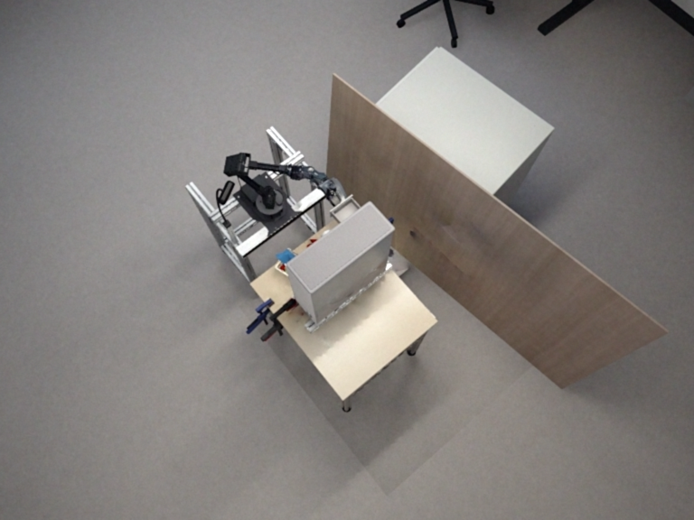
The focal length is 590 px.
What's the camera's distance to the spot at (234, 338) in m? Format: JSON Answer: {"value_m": 3.08}
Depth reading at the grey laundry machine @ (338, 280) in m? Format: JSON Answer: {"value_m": 2.02}
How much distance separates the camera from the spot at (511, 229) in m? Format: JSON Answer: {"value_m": 2.36}
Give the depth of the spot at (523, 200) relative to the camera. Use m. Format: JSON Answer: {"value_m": 3.35}
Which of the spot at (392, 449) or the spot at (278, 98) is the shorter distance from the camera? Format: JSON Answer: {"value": "spot at (392, 449)"}
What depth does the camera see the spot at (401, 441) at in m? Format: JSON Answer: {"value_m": 2.90}
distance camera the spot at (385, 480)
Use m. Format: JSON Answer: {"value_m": 2.84}
